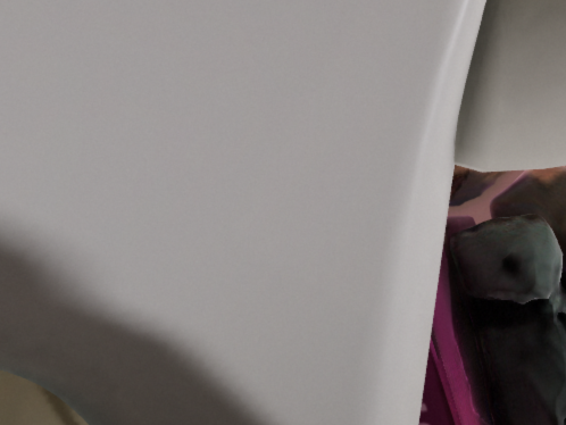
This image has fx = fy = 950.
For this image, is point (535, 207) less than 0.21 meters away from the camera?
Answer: nope
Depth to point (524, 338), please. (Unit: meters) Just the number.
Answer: 0.47
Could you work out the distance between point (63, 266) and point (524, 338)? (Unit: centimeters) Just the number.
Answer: 46
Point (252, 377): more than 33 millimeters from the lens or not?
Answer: yep
